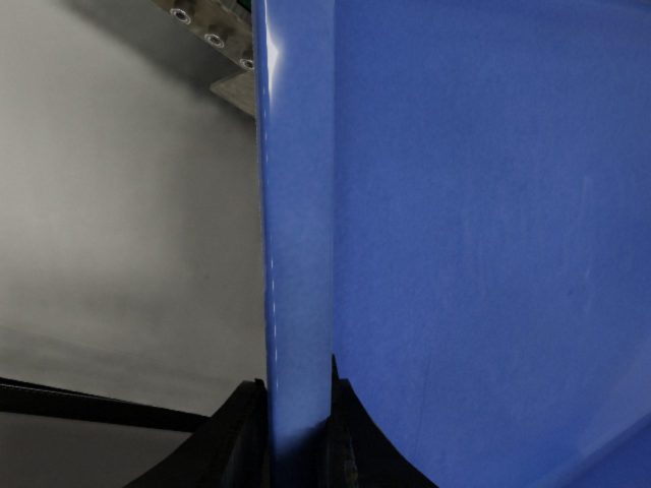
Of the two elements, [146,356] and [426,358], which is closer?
[426,358]

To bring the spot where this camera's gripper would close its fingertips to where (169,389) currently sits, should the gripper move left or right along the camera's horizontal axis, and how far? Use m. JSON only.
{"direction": "left", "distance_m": 0.068}

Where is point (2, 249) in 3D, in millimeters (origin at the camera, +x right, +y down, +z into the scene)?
(-123, 2, 180)

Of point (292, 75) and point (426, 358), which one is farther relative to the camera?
point (426, 358)

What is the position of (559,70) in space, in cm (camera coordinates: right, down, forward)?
(7.6, -5.6, 15.4)

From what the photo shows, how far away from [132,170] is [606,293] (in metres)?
0.216

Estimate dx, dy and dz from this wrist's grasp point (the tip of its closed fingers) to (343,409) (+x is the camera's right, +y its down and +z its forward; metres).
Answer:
(0.008, -0.006, -0.020)

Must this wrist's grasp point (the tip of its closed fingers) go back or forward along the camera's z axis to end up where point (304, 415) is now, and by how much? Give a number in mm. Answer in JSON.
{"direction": "back", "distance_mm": 29}

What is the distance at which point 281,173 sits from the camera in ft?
0.237

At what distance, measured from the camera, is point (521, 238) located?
0.536 ft

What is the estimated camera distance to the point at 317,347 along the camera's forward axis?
0.277 ft

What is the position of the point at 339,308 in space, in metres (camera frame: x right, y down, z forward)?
(0.004, 0.017, 0.126)

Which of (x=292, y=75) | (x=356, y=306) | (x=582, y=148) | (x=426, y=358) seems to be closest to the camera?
(x=292, y=75)

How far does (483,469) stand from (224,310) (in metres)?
0.136

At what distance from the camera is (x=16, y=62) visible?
17.9 cm

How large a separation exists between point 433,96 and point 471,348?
8.6 cm

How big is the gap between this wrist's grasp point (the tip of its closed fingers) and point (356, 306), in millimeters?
29

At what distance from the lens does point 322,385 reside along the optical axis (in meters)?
0.087

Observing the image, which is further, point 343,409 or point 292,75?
point 343,409

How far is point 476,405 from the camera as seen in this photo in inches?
6.79

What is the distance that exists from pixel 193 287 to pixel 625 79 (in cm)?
20.0

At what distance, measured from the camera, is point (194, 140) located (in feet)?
0.732

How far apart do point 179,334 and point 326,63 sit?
0.182m

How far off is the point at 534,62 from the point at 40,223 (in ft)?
0.619

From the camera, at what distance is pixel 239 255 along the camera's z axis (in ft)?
0.790

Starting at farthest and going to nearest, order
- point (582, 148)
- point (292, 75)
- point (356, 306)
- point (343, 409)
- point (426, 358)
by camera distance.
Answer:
point (582, 148)
point (426, 358)
point (356, 306)
point (343, 409)
point (292, 75)

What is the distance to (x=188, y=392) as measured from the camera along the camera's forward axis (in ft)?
0.743
